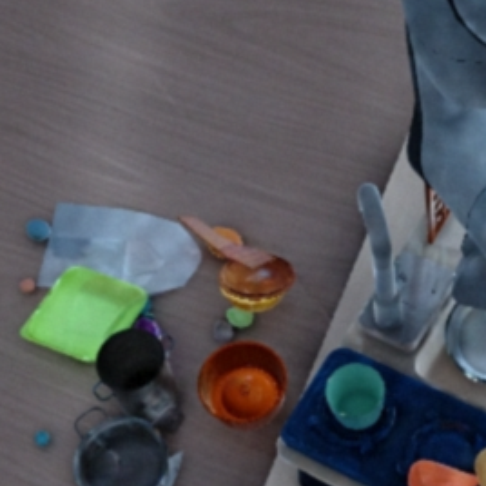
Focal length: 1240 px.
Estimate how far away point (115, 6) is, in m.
1.58
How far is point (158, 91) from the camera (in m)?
1.51
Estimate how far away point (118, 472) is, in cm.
131.2
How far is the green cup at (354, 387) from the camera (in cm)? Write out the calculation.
True span ~ 6.1 cm
Edge pixels: (354, 362), (354, 429)
Span in the image = 429 - 362 = 67 px
Distance from the camera = focal length * true span / span in the image = 1240 * 6.1 / 67 = 112.9 cm
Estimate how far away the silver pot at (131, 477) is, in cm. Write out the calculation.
True span ~ 9.8 cm
Edge pixels: (74, 462), (168, 462)
Span in the image = 168 - 74 = 94 px
Distance from the camera = focal length * true span / span in the image = 1240 * 9.8 / 94 = 129.3 cm
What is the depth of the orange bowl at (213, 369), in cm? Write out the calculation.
True span ~ 9.6 cm
Edge pixels: (242, 340), (242, 429)
Span in the image = 429 - 340 = 89 px
Distance from the camera = focal length * true span / span in the image = 1240 * 9.6 / 89 = 133.8 cm
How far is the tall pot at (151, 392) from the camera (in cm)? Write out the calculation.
True span ~ 8.1 cm
Edge pixels: (96, 370), (173, 378)
Span in the image = sqrt((173 - 96)**2 + (378 - 370)**2) = 77 px
Distance from the camera = focal length * true span / span in the image = 1240 * 8.1 / 77 = 130.4 cm
